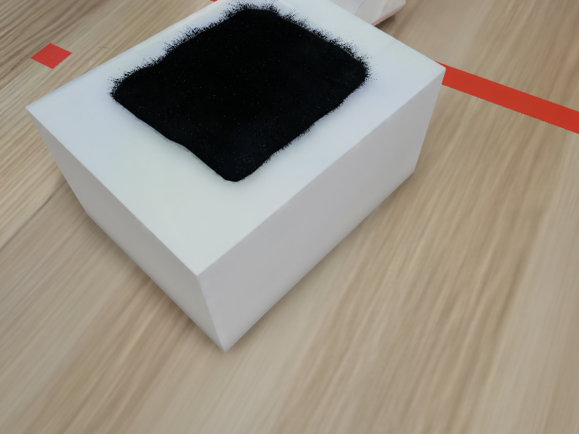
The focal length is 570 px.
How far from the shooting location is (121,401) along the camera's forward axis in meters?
0.248

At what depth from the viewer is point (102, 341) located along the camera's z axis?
10.39 inches

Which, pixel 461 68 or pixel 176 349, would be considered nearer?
pixel 176 349

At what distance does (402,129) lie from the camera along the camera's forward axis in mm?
269

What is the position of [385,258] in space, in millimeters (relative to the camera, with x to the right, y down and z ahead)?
(50, 21, 295)

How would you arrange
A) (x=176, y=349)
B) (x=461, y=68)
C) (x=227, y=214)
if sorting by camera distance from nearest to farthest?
(x=227, y=214) < (x=176, y=349) < (x=461, y=68)

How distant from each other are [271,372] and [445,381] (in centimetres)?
7.9

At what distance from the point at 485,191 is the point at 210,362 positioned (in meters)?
0.180

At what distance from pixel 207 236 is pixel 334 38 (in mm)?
127

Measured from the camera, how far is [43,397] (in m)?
0.248

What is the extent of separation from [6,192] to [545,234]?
29.5 centimetres

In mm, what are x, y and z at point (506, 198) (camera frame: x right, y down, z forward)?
(123, -10, 320)

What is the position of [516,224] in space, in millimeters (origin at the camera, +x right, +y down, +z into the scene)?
(124, 4, 310)

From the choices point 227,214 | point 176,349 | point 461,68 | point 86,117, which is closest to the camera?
point 227,214

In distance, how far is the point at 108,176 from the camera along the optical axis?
220 millimetres

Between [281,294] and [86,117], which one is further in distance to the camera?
[281,294]

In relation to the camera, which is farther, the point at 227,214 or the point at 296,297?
the point at 296,297

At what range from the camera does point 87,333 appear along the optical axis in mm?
266

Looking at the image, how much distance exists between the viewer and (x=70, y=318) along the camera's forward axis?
0.270m

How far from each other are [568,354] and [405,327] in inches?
3.03

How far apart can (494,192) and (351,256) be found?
3.76 inches

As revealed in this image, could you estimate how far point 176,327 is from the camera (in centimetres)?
26.9

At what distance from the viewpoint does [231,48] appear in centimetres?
25.7
